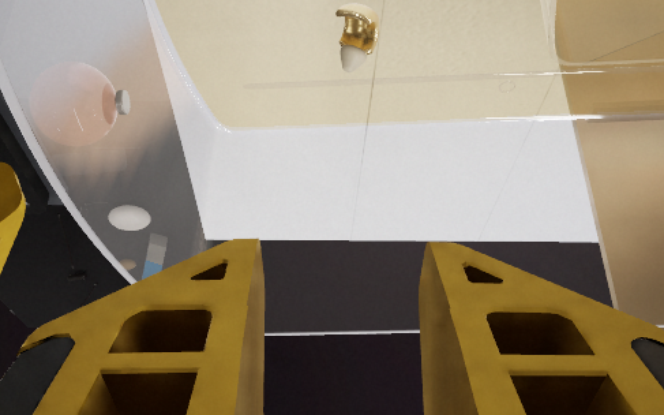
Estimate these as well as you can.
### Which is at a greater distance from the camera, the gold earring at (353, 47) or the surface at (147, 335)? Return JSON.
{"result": "gold earring at (353, 47)"}

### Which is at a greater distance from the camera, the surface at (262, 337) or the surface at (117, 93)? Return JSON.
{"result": "surface at (117, 93)"}

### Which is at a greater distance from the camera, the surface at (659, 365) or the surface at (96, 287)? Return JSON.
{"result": "surface at (96, 287)"}

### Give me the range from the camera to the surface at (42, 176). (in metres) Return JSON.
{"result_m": 0.385}

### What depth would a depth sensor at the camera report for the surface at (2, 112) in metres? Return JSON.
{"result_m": 0.335}

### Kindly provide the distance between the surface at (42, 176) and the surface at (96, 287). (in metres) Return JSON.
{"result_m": 0.783}

